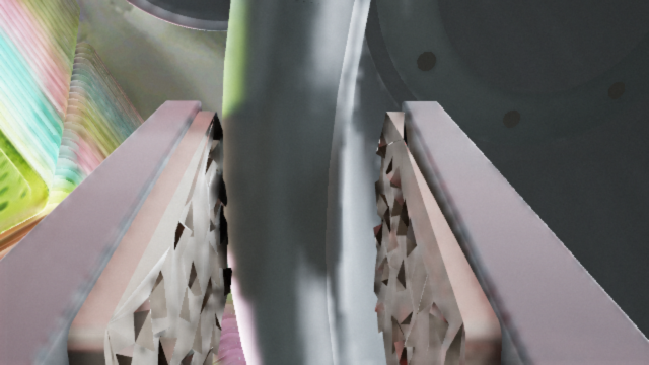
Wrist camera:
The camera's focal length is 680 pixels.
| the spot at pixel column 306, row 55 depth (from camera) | 6.5 cm |
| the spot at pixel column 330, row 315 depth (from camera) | 8.4 cm |
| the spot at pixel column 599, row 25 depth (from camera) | 27.5 cm |
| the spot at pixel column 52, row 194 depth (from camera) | 41.1 cm |
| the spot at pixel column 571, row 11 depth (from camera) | 26.9 cm |
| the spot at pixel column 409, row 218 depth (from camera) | 5.7 cm |
